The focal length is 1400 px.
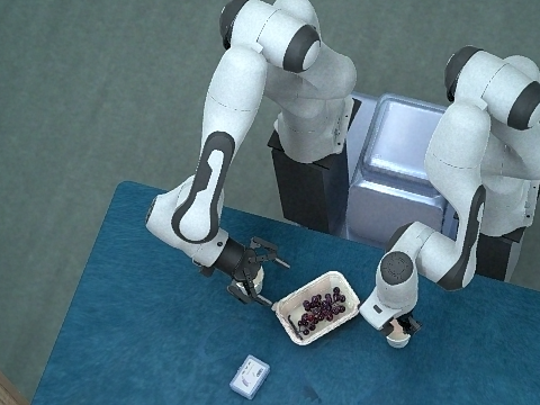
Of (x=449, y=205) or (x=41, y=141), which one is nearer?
(x=449, y=205)

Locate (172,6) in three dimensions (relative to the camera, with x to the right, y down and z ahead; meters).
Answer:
(-0.317, -0.640, 4.581)

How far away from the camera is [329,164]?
3478 millimetres

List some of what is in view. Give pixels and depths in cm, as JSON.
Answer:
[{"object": "plastic box", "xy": [252, 377], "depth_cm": 325.6}]

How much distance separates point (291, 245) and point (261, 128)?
102.9 centimetres

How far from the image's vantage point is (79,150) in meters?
4.402

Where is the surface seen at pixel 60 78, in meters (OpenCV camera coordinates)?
(-0.672, -0.398, 4.510)

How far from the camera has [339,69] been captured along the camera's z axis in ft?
10.324

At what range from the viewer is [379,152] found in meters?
3.455

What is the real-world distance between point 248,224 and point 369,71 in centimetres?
115.2

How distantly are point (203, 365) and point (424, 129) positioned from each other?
31.34 inches

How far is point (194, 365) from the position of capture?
3.311 m

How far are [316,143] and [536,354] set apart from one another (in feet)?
2.396

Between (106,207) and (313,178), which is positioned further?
(106,207)

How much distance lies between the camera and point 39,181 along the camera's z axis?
4370mm

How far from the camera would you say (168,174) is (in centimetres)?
434.3

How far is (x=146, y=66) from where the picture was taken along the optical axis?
14.763 feet

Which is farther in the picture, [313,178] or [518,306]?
[313,178]
